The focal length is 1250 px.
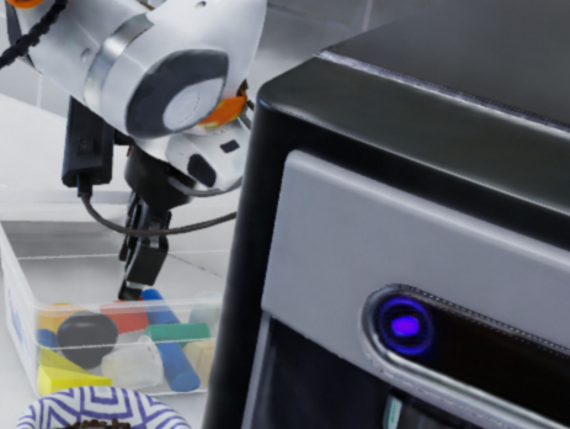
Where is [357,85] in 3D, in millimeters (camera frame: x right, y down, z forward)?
(38, -68, 670)

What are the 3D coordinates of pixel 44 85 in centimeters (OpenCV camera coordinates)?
(-29.0, -15.6, 148.9)

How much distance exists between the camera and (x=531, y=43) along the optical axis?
793 millimetres

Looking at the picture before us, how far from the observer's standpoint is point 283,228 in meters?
0.637

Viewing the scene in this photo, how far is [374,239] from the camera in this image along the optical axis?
2.002ft

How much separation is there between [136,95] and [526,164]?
43.9cm

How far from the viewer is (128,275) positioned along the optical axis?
3.819 ft

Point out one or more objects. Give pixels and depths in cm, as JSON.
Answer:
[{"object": "patterned paper bowl", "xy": [138, 407], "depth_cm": 109.3}]

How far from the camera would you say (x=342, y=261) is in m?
0.623

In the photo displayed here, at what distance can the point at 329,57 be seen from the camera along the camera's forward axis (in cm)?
70.5

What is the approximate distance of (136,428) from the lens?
1.092 metres

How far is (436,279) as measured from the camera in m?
0.599
